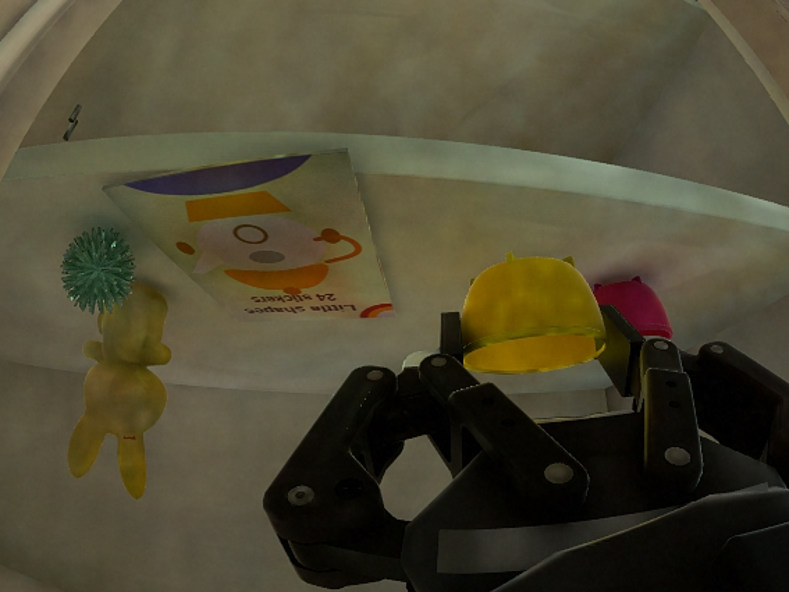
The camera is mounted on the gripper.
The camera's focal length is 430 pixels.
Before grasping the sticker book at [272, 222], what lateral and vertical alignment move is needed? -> left by 103 millimeters, up by 44 millimeters
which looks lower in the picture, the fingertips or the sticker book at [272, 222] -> the fingertips
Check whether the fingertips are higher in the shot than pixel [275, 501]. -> yes
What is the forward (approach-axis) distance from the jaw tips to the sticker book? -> 6 millimeters
